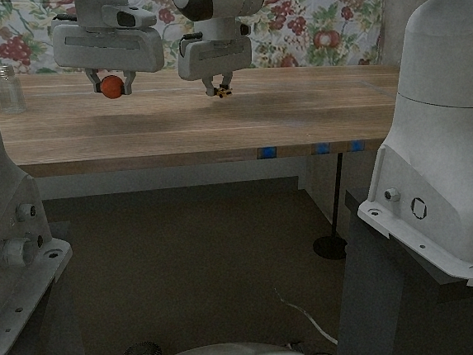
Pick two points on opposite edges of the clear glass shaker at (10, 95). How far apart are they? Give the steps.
Actual size ≈ 7.6 cm
Opposite edges: (6, 76), (14, 113)
Size in the image = √((14 − 6)² + (113 − 76)²) = 38 px
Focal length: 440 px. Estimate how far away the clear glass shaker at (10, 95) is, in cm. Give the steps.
Depth = focal length × actual size / size in the image = 440 × 7.6 / 38 = 88.0 cm
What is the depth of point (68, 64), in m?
0.80
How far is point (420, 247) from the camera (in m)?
0.45
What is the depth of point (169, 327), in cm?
154.8
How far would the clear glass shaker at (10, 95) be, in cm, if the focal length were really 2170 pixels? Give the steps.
Depth = focal length × actual size / size in the image = 2170 × 7.6 / 38 = 434.0 cm
